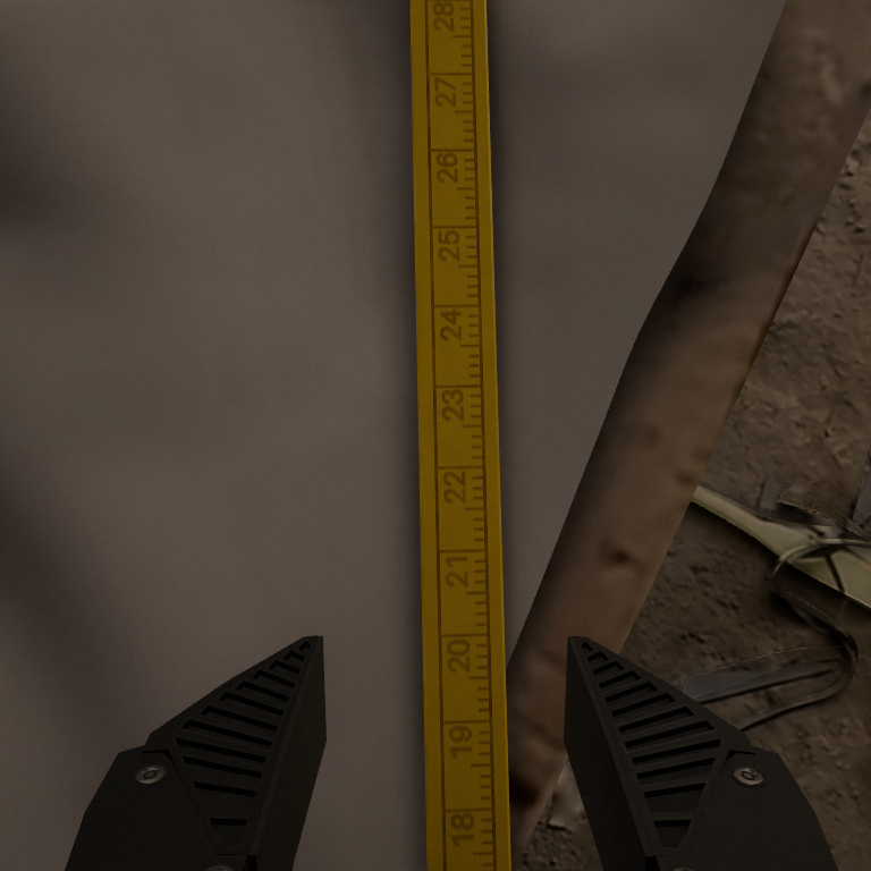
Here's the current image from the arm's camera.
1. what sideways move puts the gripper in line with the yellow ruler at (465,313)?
Right by 7mm
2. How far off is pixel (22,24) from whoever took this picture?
240mm
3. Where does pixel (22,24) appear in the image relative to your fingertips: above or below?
Above
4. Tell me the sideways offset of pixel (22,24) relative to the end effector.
Left by 135mm
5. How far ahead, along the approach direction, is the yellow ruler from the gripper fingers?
79mm
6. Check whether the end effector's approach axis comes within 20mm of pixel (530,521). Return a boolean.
False
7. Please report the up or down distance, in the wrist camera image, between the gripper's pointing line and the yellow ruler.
Up by 82mm
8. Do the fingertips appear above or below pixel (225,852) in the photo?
Above
